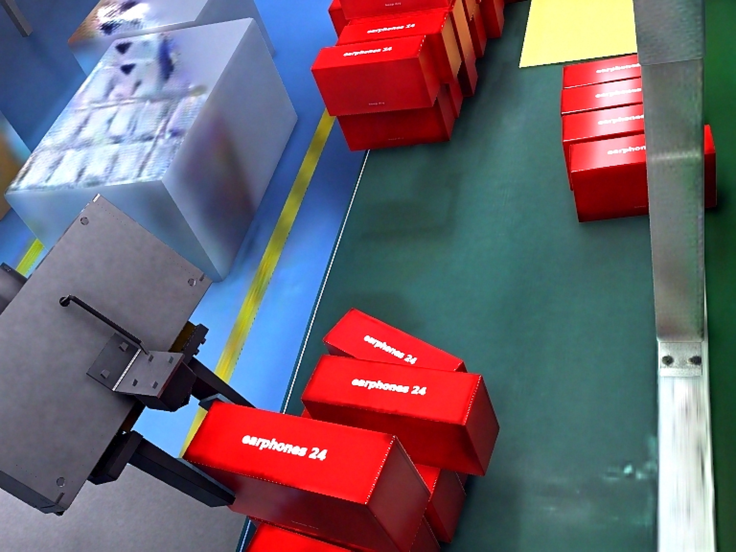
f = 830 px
> Quick one: depth of the grey metal post seen at (670, 59), in cm? Roughly is fine.
49 centimetres
> What's the distance from my viewpoint to the red box seen at (258, 467), in cm? Roughly is fine.
45 centimetres
> what is distance of the spot at pixel (262, 438) to the camera
Use cm. Roughly is fine.
46 centimetres
> What is the direct line distance between the grey metal post seen at (670, 59) and the spot at pixel (177, 41), in cm? Roughly is fine.
174 centimetres
> quick q: the spot at pixel (541, 441) under 30 centimetres from the cam? Return a boolean.
false
> The spot at pixel (730, 388) closer than the spot at pixel (177, 41)? Return a boolean.
true
> The spot at pixel (479, 149) vs the spot at pixel (140, 284), which is nearer the lens?
the spot at pixel (140, 284)
